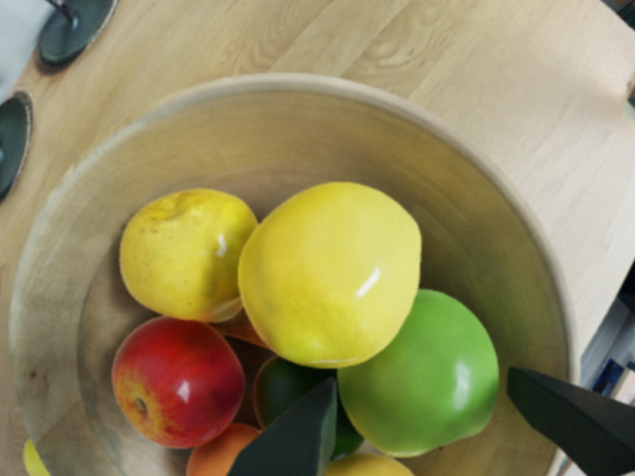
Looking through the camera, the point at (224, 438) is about 18.3 centimeters away.
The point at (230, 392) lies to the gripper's left.
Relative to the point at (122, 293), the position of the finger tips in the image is lower.
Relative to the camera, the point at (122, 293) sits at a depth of 18.7 centimeters.
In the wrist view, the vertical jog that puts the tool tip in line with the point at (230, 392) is 1.0 centimeters down.
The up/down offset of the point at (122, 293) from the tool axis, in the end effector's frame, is 4.2 centimeters up.
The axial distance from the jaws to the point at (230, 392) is 1.7 centimeters.
